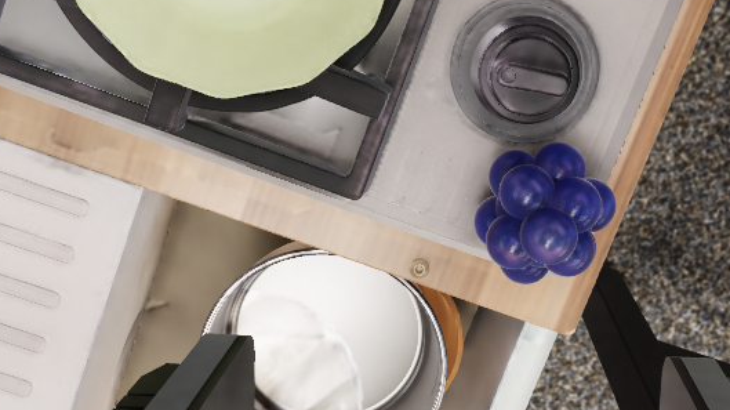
Give your best guess for how wide the blue fruit @ column 566, row 210 is. Answer in cm. Digits only.
4.7
What's the range from the camera to the blue fruit @ column 566, row 210? Answer in cm. Digits only.
30.0
